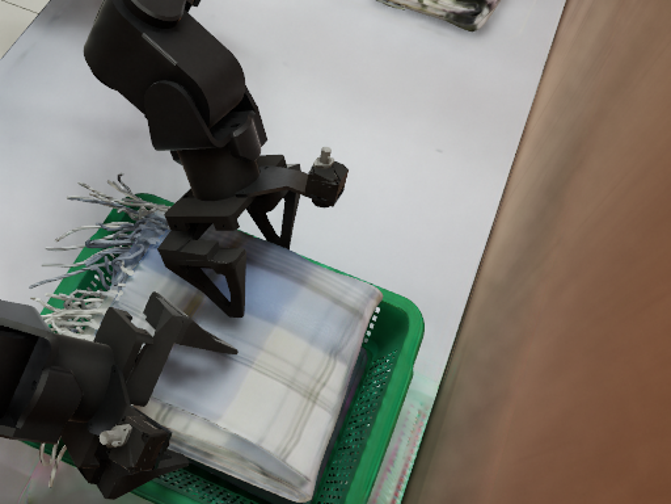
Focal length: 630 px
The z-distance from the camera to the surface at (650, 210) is 28 cm.
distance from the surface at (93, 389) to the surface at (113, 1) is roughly 26 cm
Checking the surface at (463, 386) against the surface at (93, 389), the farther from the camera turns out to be the surface at (463, 386).
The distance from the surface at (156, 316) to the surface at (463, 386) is 28 cm.
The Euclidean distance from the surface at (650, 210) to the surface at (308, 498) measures 37 cm.
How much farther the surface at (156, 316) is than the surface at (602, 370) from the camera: 21 cm.
